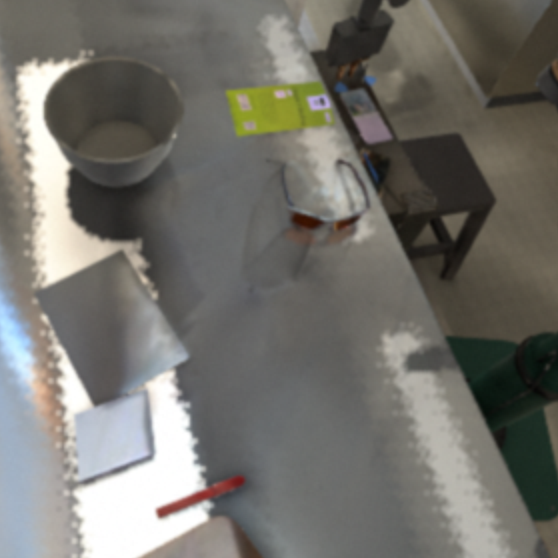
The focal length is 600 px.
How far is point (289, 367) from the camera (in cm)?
93.0
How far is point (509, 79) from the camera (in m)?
2.365
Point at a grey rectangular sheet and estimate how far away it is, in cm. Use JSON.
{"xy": [101, 321], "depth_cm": 94.5}
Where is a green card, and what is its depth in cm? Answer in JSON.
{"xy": [301, 109], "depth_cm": 116.4}
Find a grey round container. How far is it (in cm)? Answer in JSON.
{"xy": [109, 103], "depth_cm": 109.6}
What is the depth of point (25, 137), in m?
1.103
